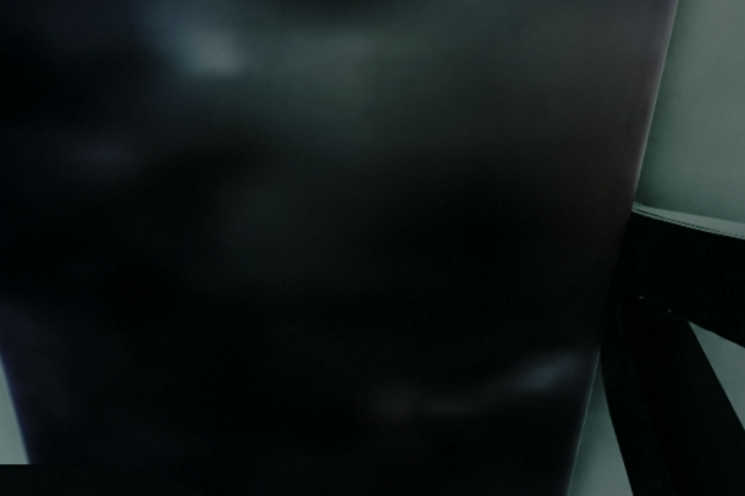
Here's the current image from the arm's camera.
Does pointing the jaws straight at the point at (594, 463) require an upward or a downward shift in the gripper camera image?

down

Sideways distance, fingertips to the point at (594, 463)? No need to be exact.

right: 0.05 m

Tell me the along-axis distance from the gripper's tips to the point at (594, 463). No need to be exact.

roughly 0.01 m

